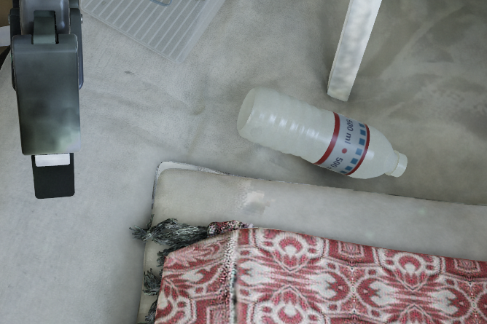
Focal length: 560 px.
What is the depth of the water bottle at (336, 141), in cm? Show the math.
Physical size ≈ 19.1 cm
Endpoints: (241, 107), (396, 163)
Apparent size = √((396 − 241)² + (163 − 107)²) = 165 px
Distance = focal length × physical size ÷ apparent size = 560 × 19.1 ÷ 165 = 64.8 cm
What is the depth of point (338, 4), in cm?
78.9
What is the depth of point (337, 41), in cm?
76.2
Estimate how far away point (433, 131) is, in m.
0.691
